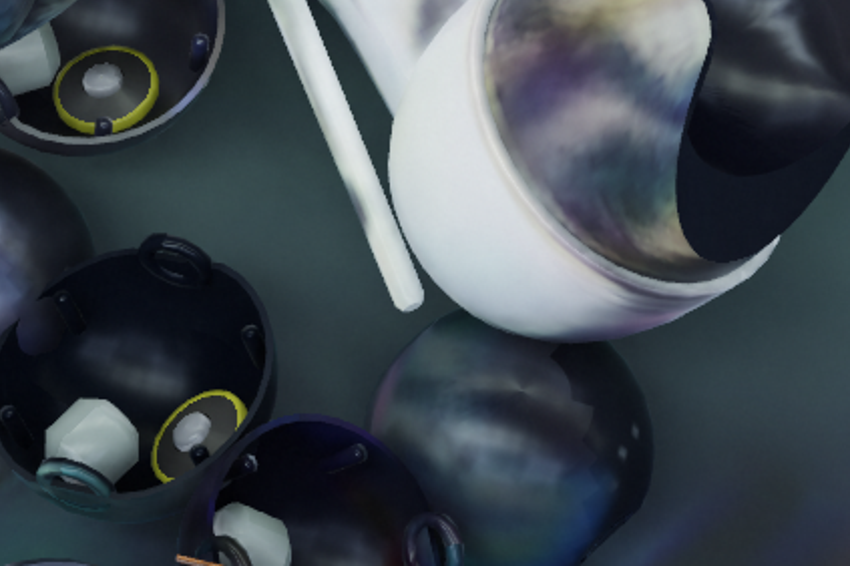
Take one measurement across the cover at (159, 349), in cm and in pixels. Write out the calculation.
Actual span ≈ 9.1 cm
Opposite edges: (30, 488), (233, 271)
Apparent span = √((233 − 30)² + (488 − 271)²) = 297 px
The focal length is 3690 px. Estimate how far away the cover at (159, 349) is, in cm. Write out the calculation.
Depth = focal length × actual span / apparent span = 3690 × 9.1 / 297 = 113.1 cm
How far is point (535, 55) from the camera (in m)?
1.044
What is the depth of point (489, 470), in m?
1.094
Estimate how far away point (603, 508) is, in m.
1.105
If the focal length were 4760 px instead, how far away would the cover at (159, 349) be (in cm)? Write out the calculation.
Depth = focal length × actual span / apparent span = 4760 × 9.1 / 297 = 145.8 cm
